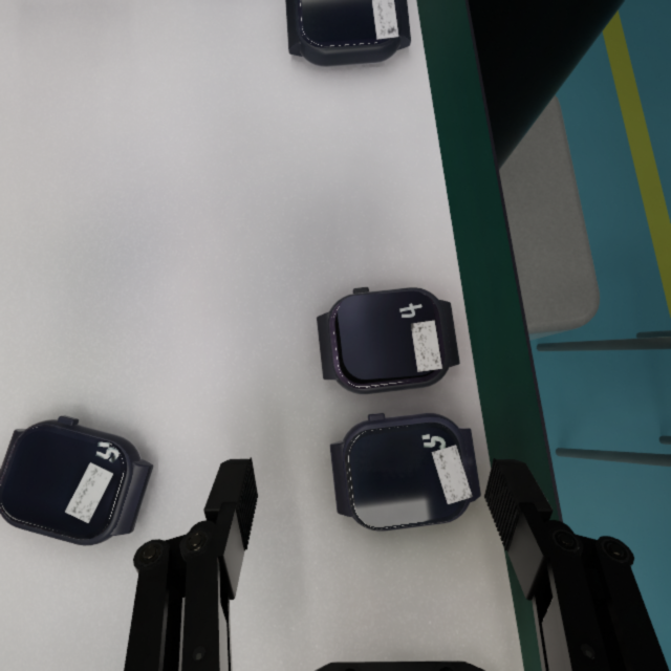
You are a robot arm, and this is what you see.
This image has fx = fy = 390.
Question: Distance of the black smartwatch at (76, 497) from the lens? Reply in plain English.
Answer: The photo places the black smartwatch at (76, 497) at a depth of 14.8 centimetres.

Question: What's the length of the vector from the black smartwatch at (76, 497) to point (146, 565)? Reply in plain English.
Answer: The segment joining the black smartwatch at (76, 497) and point (146, 565) has a length of 8.3 centimetres.

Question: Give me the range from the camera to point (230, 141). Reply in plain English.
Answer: Looking through the camera, point (230, 141) is about 18.3 centimetres away.

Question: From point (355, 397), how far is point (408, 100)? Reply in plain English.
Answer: From point (355, 397) to point (408, 100) it is 14.1 centimetres.

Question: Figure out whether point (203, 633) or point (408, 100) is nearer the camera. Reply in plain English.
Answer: In the comparison between point (408, 100) and point (203, 633), the closer to the camera is point (203, 633).

